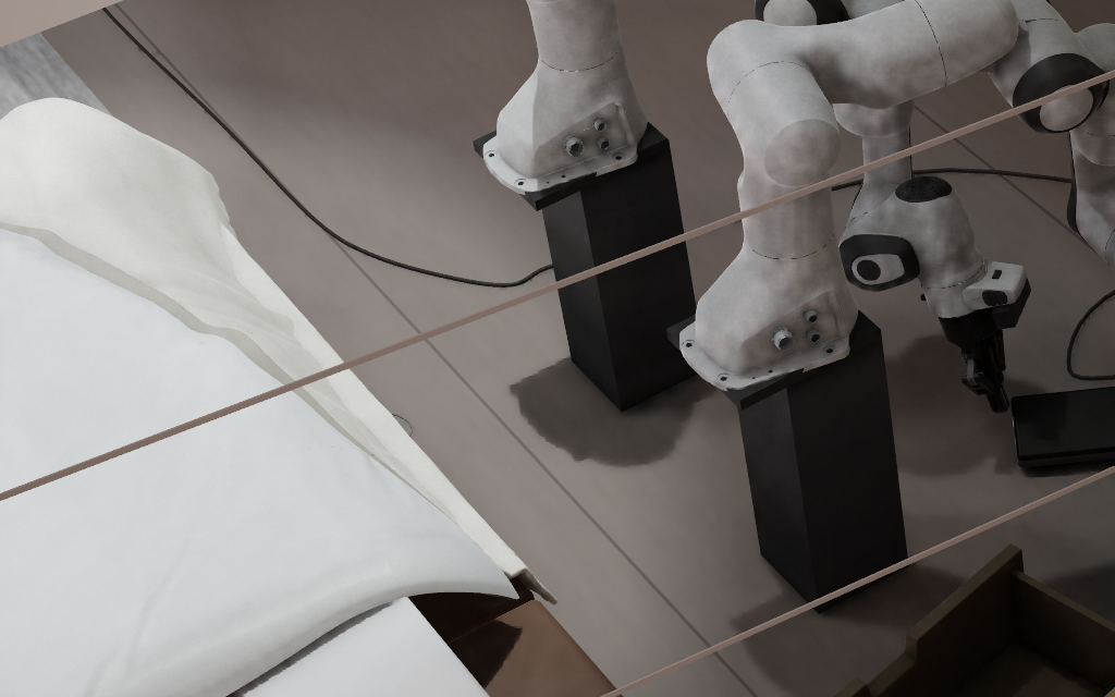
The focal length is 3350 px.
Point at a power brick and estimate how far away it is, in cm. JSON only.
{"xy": [1091, 424], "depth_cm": 443.5}
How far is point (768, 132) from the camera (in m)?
3.803
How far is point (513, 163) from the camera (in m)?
4.407
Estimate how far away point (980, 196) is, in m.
4.912
